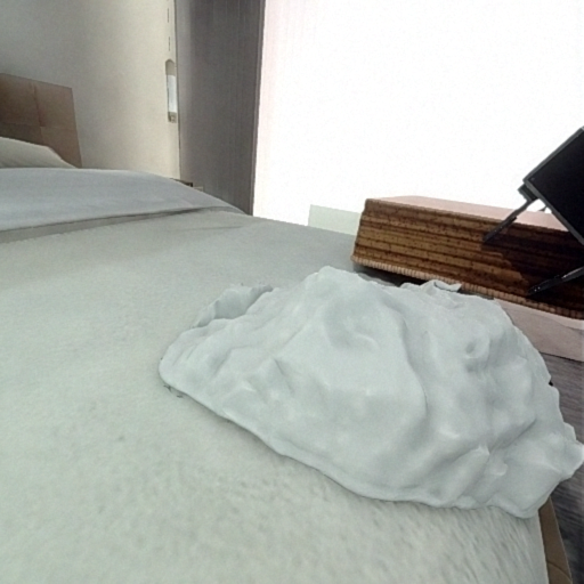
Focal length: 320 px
<question>does the white clothes at x=418, y=391 exceed 39 cm in distance from the camera
(Y/N)</question>
<answer>N</answer>
<question>Who's closer to the camera, point x=187, y=459 or point x=577, y=351?</question>
<answer>Point x=187, y=459</answer>
<question>What distance separates point x=175, y=481 from the camera?</question>
<answer>22.1 cm</answer>
<question>What's the z-distance of point x=95, y=527 from the camera?</question>
<answer>19.0 cm</answer>
<question>Say the depth of point x=226, y=253.</question>
<answer>68.6 cm</answer>
